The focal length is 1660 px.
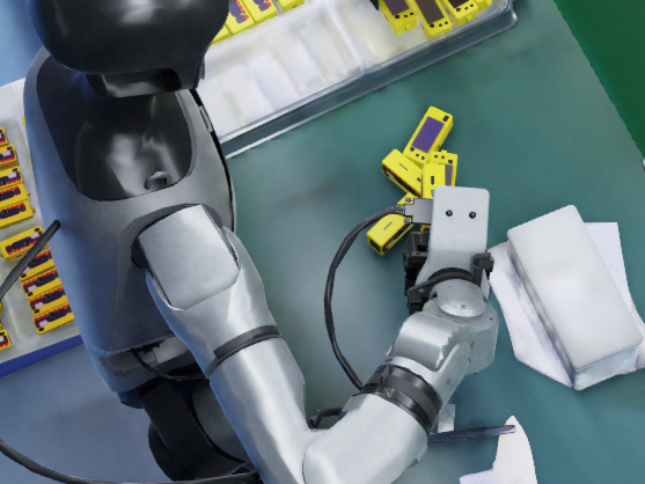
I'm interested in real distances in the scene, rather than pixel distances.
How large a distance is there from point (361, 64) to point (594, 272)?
1.083 feet

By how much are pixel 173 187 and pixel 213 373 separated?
15.0 centimetres

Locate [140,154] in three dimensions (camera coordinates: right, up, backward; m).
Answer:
(-0.140, 0.067, -1.282)

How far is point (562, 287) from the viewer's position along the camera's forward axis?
4.953 feet

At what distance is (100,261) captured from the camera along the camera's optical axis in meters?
1.30

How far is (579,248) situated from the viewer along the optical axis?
1.52 meters

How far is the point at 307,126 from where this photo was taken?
1660 millimetres

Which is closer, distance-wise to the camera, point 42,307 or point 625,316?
point 625,316

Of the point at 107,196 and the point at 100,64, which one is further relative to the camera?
the point at 107,196

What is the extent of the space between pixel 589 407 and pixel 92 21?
0.64 metres

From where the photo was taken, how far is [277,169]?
5.390 feet

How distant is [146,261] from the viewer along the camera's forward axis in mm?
1314

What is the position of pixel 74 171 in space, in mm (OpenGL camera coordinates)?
(-191, 54, -1281)

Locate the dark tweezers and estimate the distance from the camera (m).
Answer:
(488, 431), 1.521 m

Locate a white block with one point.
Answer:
[570,283]

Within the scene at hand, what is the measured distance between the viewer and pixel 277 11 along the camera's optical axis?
67.38 inches

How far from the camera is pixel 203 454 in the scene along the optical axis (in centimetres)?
162.9

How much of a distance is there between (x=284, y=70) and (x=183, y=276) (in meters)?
0.47
